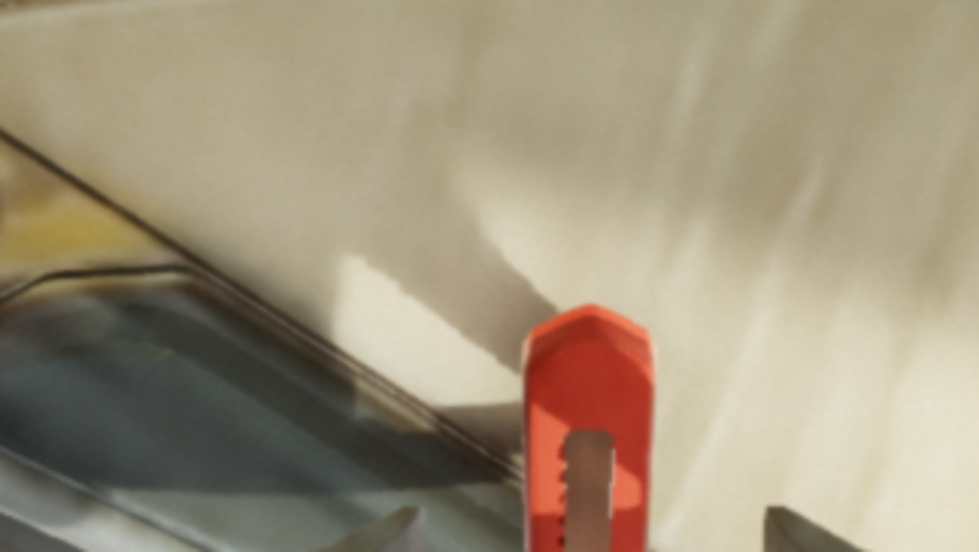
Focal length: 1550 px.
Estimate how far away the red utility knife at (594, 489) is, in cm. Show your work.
Real size ≈ 1.7 cm
Edges: (524, 489), (650, 489)
Size in the image = 650 - 524 = 126 px
Depth = focal length * real size / size in the image = 1550 * 1.7 / 126 = 20.9 cm
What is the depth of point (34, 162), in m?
0.19
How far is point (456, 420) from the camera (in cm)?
22.4
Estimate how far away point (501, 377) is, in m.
0.22
